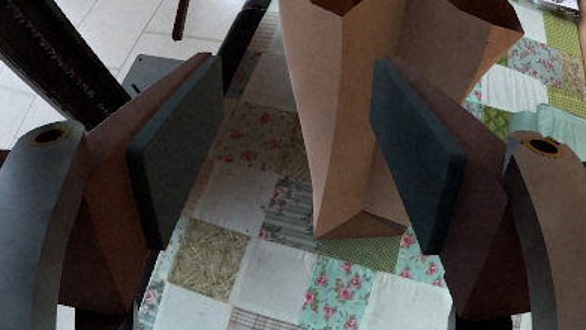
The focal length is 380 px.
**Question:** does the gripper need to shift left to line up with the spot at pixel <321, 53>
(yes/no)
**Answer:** No.

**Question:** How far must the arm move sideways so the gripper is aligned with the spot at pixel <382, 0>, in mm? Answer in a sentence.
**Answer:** Relative to the jaws, the side-to-side position of the spot at pixel <382, 0> is 36 mm right.

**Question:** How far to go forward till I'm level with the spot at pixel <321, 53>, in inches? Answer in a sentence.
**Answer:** Ignoring sideways offset, the spot at pixel <321, 53> is ahead of the fingertips along the tool axis by 2.2 in.

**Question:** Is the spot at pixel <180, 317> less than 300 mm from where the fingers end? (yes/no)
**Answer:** No.

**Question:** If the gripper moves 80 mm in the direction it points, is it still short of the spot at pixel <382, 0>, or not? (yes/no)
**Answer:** No.

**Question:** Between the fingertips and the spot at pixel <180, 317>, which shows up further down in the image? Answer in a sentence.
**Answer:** In the image, the spot at pixel <180, 317> appears further down.

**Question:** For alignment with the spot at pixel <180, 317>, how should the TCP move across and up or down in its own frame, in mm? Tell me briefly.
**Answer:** Shift 141 mm left and 322 mm down.

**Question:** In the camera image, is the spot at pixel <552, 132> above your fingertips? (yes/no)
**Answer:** No.

